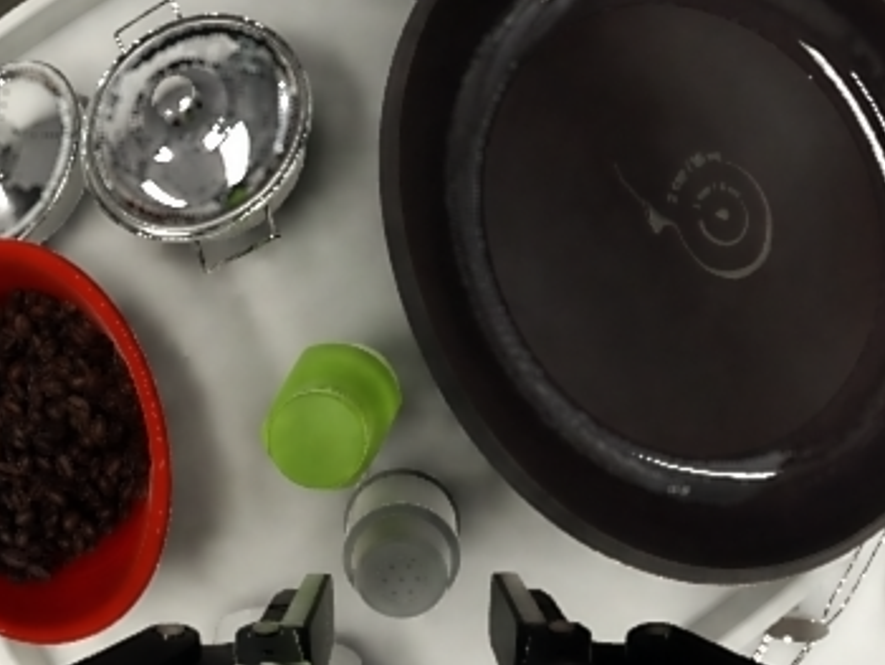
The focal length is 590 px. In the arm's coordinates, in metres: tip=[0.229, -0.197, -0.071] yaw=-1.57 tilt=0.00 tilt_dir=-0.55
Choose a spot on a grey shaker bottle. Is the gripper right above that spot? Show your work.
Grey shaker bottle: at (405, 565)
Where the gripper would land: (409, 581)
Offset right in the picture: about -0.001 m
Offset up in the picture: about 0.005 m
Picture right, in the arm's axes = (cos(yaw), sin(yaw)) = (cos(-1.57), sin(-1.57)) = (0.001, -1.000)
Picture up, in the arm's axes = (-sin(yaw), cos(yaw)) = (1.000, 0.001)
Move = offset right * picture right + offset up * picture up = -0.001 * (0.001, -1.000) + 0.005 * (1.000, 0.001) = (0.005, 0.001) m
Target = tip + move = (0.229, -0.197) + (0.005, 0.001) = (0.234, -0.196) m
Distance to move = sqrt(0.005^2 + 0.001^2) = 0.005 m
Lined up (within 0.02 m)? 0.005 < 0.02, so yes
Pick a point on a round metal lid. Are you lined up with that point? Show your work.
Round metal lid: at (16, 185)
Where the gripper would land: (409, 581)
Offset right in the picture: about -0.177 m
Offset up in the picture: about 0.142 m
Picture right, in the arm's axes = (cos(yaw), sin(yaw)) = (cos(-1.57), sin(-1.57)) = (0.001, -1.000)
Picture up, in the arm's axes = (-sin(yaw), cos(yaw)) = (1.000, 0.001)
Move = offset right * picture right + offset up * picture up = -0.177 * (0.001, -1.000) + 0.142 * (1.000, 0.001) = (0.142, 0.177) m
Target = tip + move = (0.229, -0.197) + (0.142, 0.177) = (0.371, -0.020) m
Distance to move = sqrt(0.142^2 + 0.177^2) = 0.227 m
Lined up (within 0.02 m)? 0.227 >= 0.02, so no
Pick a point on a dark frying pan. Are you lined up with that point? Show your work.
Dark frying pan: at (648, 279)
Where the gripper would land: (409, 581)
Offset right in the picture: about 0.105 m
Offset up in the picture: about 0.102 m
Picture right, in the arm's axes = (cos(yaw), sin(yaw)) = (cos(-1.57), sin(-1.57)) = (0.001, -1.000)
Picture up, in the arm's axes = (-sin(yaw), cos(yaw)) = (1.000, 0.001)
Move = offset right * picture right + offset up * picture up = 0.105 * (0.001, -1.000) + 0.102 * (1.000, 0.001) = (0.102, -0.105) m
Target = tip + move = (0.229, -0.197) + (0.102, -0.105) = (0.331, -0.302) m
Distance to move = sqrt(0.102^2 + (-0.105)^2) = 0.146 m
Lined up (within 0.02 m)? 0.146 >= 0.02, so no
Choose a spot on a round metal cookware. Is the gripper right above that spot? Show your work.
Round metal cookware: at (246, 89)
Where the gripper would land: (409, 581)
Offset right in the picture: about -0.061 m
Offset up in the picture: about 0.169 m
Picture right, in the arm's axes = (cos(yaw), sin(yaw)) = (cos(-1.57), sin(-1.57)) = (0.001, -1.000)
Picture up, in the arm's axes = (-sin(yaw), cos(yaw)) = (1.000, 0.001)
Move = offset right * picture right + offset up * picture up = -0.061 * (0.001, -1.000) + 0.169 * (1.000, 0.001) = (0.169, 0.061) m
Target = tip + move = (0.229, -0.197) + (0.169, 0.061) = (0.398, -0.136) m
Distance to move = sqrt(0.169^2 + 0.061^2) = 0.180 m
Lined up (within 0.02 m)? 0.180 >= 0.02, so no
